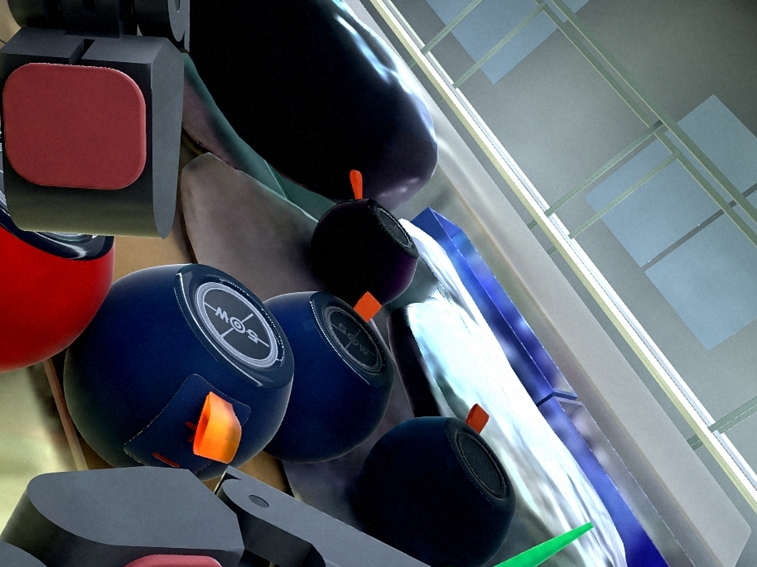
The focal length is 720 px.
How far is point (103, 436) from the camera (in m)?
0.39
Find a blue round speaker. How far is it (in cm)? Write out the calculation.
Location: (204, 394)
Edge pixels: (66, 351), (291, 386)
Span in pixels = sqrt((291 - 66)^2 + (386 - 351)^2) = 228 px
Real span ≈ 12.3 cm
Distance = focal length * real span / span in pixels = 720 * 12.3 / 228 = 38.8 cm
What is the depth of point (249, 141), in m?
0.88
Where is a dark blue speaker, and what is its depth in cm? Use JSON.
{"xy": [421, 515], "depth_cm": 53.7}
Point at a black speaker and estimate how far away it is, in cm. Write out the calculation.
Location: (350, 264)
Edge pixels: (327, 210), (397, 297)
Span in pixels = sqrt((397 - 327)^2 + (297 - 210)^2) = 112 px
Real span ≈ 12.9 cm
Distance = focal length * real span / span in pixels = 720 * 12.9 / 112 = 82.9 cm
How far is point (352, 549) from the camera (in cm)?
19.1
